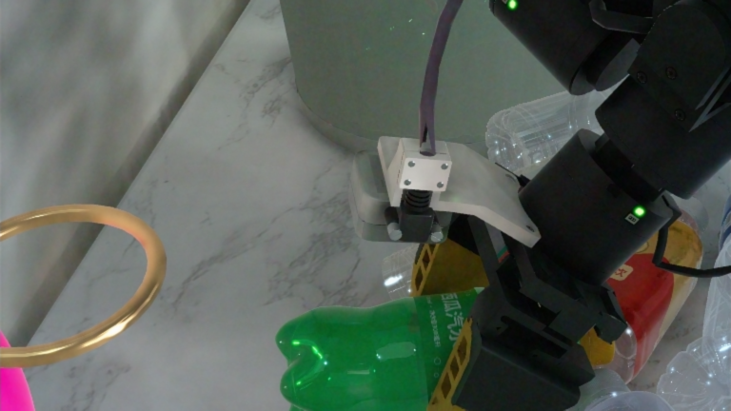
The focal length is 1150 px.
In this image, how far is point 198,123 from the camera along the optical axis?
33.56 inches

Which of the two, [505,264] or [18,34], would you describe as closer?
[505,264]

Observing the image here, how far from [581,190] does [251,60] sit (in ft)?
1.559

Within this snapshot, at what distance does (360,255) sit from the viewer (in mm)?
714

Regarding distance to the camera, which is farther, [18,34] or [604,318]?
[18,34]

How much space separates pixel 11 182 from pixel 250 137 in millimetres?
205

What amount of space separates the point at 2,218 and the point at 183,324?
0.121m

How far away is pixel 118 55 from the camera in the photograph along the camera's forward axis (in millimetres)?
797

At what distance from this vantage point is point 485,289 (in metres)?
0.500

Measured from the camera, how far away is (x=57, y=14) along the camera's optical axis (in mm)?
711

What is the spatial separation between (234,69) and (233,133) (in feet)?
0.304

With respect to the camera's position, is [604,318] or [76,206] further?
[604,318]

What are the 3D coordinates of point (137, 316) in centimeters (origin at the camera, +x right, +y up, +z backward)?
(-4.5, -2.2, -22.9)

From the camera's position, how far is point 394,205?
485mm

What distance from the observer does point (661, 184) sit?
0.487 meters

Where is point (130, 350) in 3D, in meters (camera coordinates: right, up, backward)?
(-0.135, -0.084, -0.663)

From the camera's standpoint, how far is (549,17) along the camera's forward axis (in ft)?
1.645
